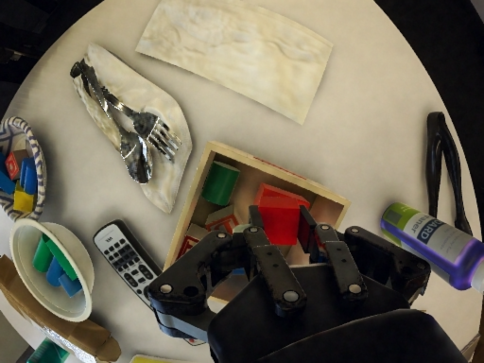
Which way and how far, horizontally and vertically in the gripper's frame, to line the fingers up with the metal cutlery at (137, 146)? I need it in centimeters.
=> You'd move 13.5 centimeters to the left and 4.7 centimeters up.
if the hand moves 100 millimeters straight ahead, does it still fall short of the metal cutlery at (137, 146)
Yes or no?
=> No
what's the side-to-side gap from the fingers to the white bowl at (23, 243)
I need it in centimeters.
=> Roughly 33.5 centimeters to the left.
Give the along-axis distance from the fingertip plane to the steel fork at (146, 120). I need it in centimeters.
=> Estimated 6.8 centimeters.
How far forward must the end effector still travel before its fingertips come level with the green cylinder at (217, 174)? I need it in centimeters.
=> It's 3.6 centimeters.
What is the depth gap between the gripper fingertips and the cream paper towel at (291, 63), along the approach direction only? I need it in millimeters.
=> That'd be 77 millimeters.
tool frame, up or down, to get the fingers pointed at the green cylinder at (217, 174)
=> In the tool frame, pointing straight at the green cylinder at (217, 174) requires the gripper to move up.
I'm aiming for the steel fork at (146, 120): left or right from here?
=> Left, as far as I can tell.
